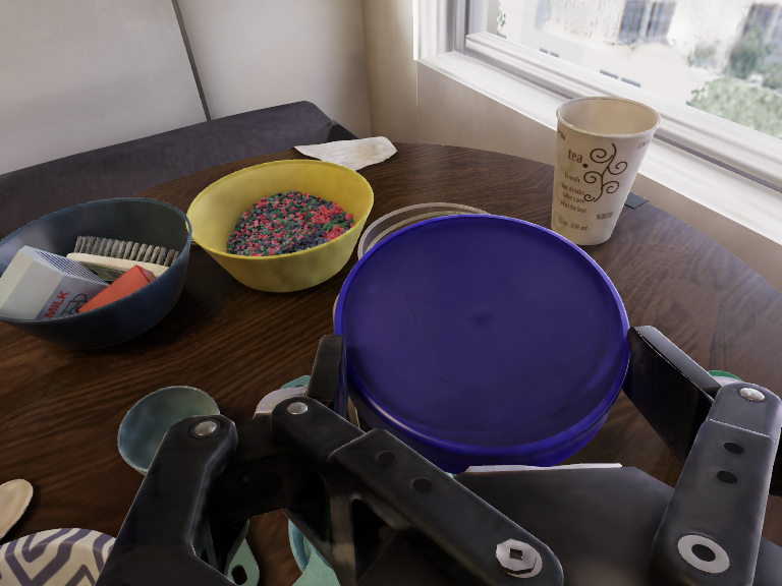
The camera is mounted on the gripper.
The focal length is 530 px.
Would the yellow bowl @ (x=256, y=271) remain out ahead of the end effector after it moves 0.5 metres forward?
no

Would the beige paper cup @ (x=611, y=157) remain out ahead of the end effector after it moves 0.1 metres forward?
yes

How big is the sideways gap from the hand to the yellow bowl @ (x=256, y=271), and which way? (in m)
left 0.140 metres

